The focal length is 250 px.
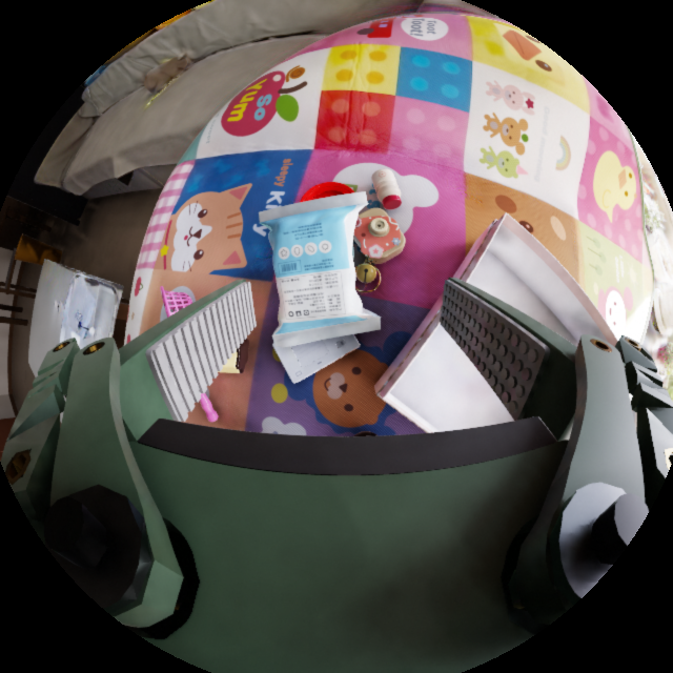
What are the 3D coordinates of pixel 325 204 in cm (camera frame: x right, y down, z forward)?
(-0.9, -10.9, 18.4)

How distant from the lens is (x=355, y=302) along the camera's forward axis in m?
0.190

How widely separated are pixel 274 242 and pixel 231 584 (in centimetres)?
19.5

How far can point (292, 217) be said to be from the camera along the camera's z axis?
0.185 m

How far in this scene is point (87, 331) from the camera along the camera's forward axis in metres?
0.423

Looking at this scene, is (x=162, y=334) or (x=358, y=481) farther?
(x=162, y=334)

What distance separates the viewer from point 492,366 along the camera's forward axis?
2.54 inches

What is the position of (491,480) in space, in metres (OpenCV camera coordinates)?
(0.015, 0.014, 0.018)

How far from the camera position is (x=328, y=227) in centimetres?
16.7

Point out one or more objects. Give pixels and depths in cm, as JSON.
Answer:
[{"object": "small white toy bottle", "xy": [384, 186], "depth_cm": 22.6}, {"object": "pink plastic toy", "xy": [165, 300], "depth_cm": 20.1}]

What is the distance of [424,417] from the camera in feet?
0.741

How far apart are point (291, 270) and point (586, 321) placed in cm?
30.5

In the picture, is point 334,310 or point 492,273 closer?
point 334,310

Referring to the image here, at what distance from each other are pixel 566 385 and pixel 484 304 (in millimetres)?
40

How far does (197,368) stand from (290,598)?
0.066 metres

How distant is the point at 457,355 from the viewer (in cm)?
22.6

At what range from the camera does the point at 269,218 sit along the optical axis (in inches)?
7.63

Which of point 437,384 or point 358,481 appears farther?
point 437,384
